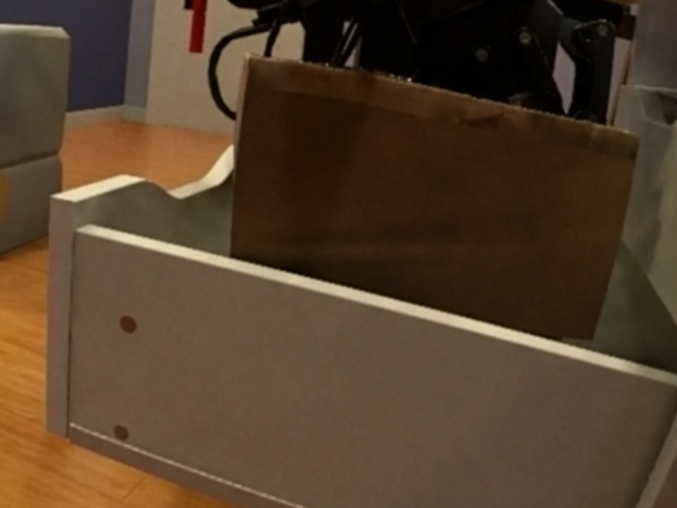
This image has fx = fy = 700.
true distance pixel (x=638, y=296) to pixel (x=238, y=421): 39.3 cm.
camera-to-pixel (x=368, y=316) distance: 30.7 cm.
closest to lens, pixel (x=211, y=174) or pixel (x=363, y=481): Pixel (x=363, y=481).
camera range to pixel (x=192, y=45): 85.6 cm.
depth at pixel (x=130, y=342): 34.2 cm.
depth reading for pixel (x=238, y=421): 33.7 cm.
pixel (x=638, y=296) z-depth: 57.1 cm.
